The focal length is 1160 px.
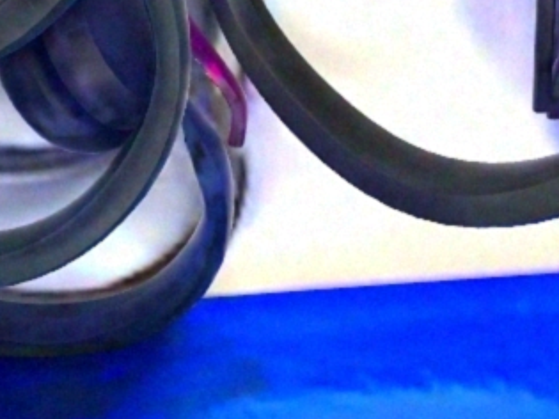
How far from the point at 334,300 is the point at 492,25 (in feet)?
0.44

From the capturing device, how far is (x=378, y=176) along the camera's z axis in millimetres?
372

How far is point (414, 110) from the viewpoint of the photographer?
0.45 m

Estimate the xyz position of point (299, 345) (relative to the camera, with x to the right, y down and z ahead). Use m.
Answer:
(0.008, 0.055, 0.469)

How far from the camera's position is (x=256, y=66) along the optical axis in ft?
1.28

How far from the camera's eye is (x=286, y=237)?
47.9 centimetres

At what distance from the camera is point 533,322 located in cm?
46.3

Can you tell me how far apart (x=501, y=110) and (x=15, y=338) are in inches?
8.51

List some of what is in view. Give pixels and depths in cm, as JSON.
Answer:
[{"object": "dark headphones", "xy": [467, 192], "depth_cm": 35.5}]

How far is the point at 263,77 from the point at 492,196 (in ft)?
0.29

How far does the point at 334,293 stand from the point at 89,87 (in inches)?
6.46

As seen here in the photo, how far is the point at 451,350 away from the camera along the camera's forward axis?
456 millimetres

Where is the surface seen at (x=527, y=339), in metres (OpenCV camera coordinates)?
(0.097, 0.051, 0.456)

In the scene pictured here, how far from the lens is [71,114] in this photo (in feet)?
1.23

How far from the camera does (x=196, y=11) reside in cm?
42.5
